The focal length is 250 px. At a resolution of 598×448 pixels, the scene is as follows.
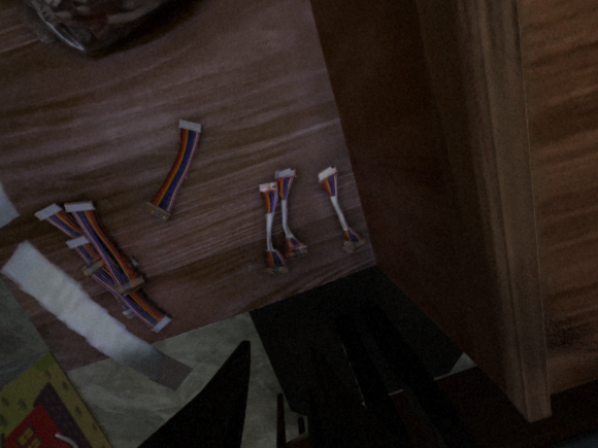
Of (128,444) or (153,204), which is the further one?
(128,444)

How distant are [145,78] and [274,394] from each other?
125.5 cm

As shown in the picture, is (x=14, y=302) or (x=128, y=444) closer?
(x=14, y=302)

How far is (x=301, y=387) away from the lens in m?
0.827

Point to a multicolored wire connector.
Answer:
[158,319]

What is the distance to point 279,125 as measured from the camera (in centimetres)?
26.6

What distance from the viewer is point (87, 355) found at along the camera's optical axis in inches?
12.02

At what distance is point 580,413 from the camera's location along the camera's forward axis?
36.03 inches

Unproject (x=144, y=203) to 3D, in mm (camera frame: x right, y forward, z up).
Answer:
(-167, 271, 22)

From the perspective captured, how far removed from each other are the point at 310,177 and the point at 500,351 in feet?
0.690

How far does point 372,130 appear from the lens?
196mm

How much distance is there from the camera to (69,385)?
99.6 centimetres

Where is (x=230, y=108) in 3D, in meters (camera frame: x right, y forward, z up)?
(-0.070, 0.258, 0.118)

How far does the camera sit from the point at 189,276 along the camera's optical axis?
0.295m

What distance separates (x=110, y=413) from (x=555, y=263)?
153.5cm

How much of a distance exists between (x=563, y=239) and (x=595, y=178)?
2.6 centimetres

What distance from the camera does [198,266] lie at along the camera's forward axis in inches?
11.53

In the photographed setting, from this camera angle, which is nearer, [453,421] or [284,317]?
[453,421]
